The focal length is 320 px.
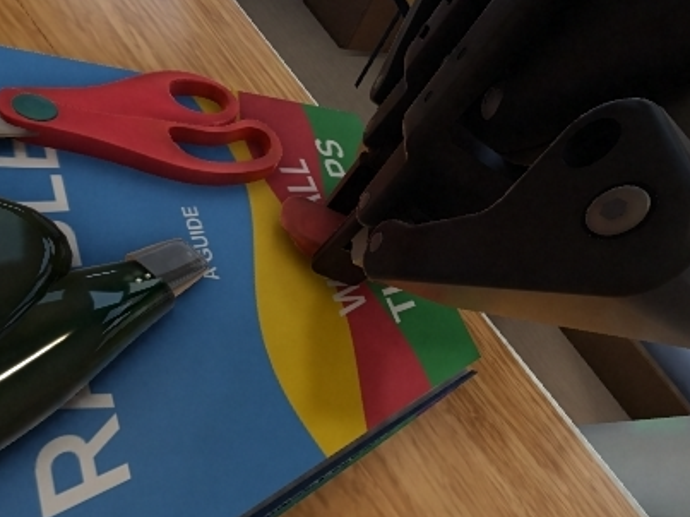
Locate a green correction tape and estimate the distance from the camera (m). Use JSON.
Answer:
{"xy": [0, 324], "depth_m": 0.059}

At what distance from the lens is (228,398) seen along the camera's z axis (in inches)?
3.47

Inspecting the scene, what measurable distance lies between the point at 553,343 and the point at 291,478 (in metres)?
1.979

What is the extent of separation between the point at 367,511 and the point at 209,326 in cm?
9.8

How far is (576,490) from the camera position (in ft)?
0.608

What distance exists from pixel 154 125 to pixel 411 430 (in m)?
0.163

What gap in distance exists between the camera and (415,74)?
0.292 feet

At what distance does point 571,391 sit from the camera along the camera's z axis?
1.535 meters

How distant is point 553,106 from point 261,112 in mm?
130

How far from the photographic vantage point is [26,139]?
9.2cm

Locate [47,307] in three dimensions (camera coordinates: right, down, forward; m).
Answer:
(-0.060, 0.010, 0.065)

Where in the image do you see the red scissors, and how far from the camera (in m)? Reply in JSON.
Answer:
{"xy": [86, 124], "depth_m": 0.097}

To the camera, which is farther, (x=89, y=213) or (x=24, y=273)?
(x=89, y=213)

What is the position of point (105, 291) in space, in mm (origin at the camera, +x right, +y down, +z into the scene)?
(-53, 8, 71)

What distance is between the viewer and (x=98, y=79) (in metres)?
0.117

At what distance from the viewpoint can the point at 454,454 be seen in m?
0.155

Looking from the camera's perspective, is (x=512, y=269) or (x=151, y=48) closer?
(x=512, y=269)

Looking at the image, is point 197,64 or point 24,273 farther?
point 197,64

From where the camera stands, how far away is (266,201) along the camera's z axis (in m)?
0.129
